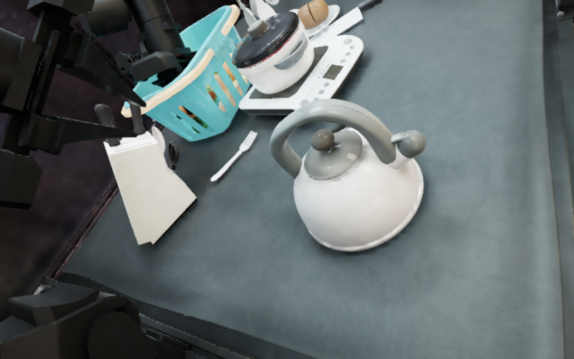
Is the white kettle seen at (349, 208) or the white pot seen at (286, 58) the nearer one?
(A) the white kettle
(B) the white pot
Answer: (A)
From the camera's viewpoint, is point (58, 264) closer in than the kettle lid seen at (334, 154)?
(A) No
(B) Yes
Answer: (A)
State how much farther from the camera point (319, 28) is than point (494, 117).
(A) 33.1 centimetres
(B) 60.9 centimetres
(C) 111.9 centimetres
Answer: (A)
